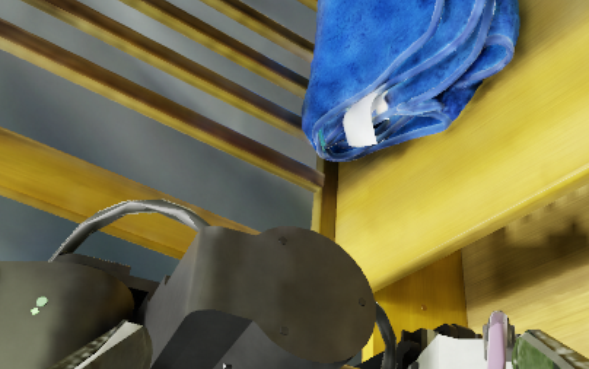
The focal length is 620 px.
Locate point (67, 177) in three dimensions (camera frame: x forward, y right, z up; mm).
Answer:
(397, -144, 5)

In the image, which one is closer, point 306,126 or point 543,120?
point 543,120

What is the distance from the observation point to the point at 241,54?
54.4cm

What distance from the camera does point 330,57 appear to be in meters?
0.500

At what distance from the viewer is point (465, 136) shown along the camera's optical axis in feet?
1.352

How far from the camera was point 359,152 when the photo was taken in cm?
48.8

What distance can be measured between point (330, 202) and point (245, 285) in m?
0.310

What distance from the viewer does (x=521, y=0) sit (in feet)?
1.372

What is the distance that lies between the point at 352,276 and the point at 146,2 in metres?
0.354

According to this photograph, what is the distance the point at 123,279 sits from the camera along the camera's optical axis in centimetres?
28.9

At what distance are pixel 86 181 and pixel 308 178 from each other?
0.614 ft

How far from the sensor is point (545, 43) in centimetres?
38.0

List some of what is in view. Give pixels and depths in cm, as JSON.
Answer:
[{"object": "blue folded towel", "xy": [392, 43], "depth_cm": 43.7}]

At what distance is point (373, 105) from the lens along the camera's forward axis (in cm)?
45.0

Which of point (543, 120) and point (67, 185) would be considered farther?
point (67, 185)

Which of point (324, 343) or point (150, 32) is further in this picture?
point (150, 32)

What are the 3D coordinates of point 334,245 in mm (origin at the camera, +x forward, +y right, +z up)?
(248, 16, -25)

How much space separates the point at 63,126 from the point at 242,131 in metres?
0.363
